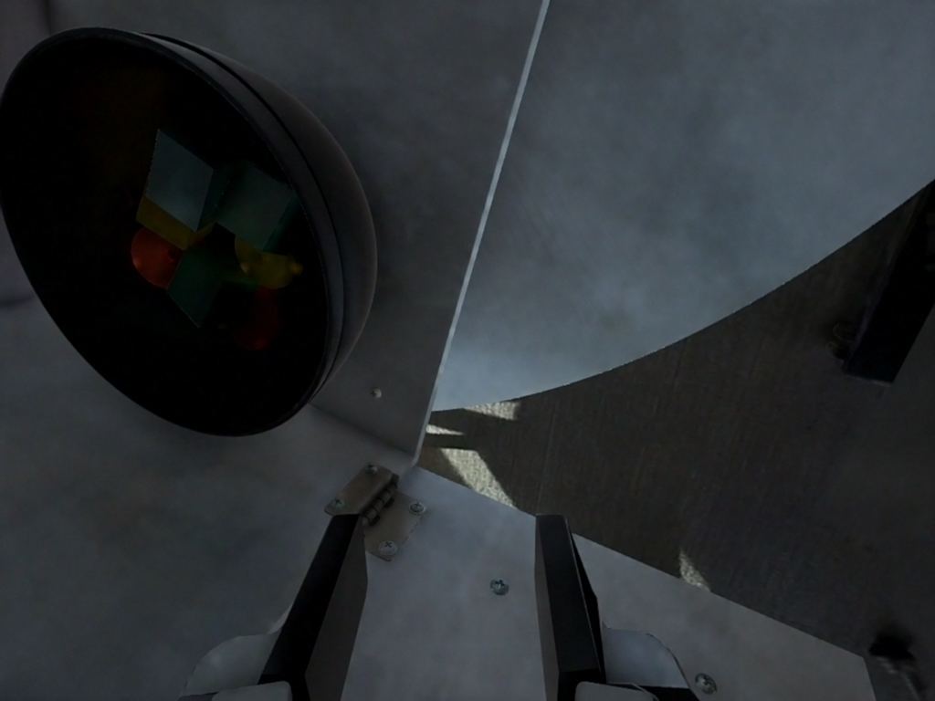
**Question:** remaining gripper advance to the pale block at pixel (x=193, y=192)?
**Answer:** 5.8 inches

**Question:** How far left or right should I steer the arm to line up with the green block at pixel (x=194, y=290)?
**Answer:** Left: 5.2 inches

**Question:** After a 12 inches push forward along its pointing axis, is the end effector still shy of the green block at pixel (x=194, y=290)? Return a boolean.
**Answer:** False

**Question:** The black bowl at pixel (x=330, y=167) - up or down from the tool axis in the wrist image?
**Answer:** Up

**Question:** Say which of the point at (x=302, y=375) and the point at (x=82, y=407) is closer to the gripper's fingertips.
**Answer:** The point at (x=302, y=375)

**Question:** Give the distance from the end effector fingertips to the point at (x=22, y=685).
**Answer:** 6.5 inches

**Question:** Approach-axis distance from fingertips to the black bowl at pixel (x=330, y=167), please.
**Answer:** 5.0 inches

